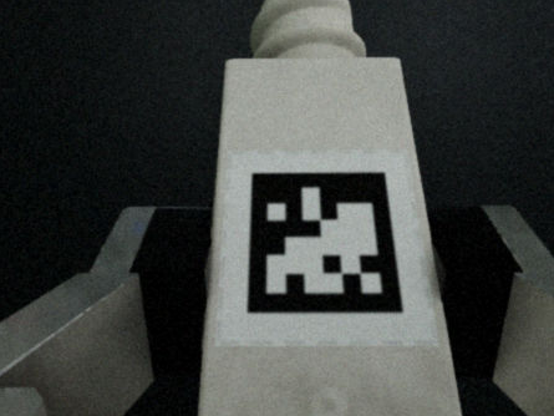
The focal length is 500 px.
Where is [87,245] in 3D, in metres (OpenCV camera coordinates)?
(-0.062, 0.010, 0.169)

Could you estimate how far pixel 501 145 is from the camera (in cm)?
18.8

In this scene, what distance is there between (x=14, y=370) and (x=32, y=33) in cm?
17.9

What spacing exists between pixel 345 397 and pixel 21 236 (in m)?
0.14

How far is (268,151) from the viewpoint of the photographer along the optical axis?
7.5 cm

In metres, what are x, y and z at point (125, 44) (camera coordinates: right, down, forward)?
(-0.061, -0.067, 0.193)

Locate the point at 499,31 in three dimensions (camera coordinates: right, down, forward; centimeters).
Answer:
(9.5, -7.6, 20.4)

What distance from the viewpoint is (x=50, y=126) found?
18.1cm

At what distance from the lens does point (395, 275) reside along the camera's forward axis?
6.8cm

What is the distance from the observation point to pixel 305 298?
0.219ft

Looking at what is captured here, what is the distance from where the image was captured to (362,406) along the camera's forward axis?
62mm

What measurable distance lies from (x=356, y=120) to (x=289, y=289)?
28 millimetres

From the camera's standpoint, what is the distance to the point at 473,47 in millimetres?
201

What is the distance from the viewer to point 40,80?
18.6 centimetres

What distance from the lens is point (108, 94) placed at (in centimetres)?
18.6
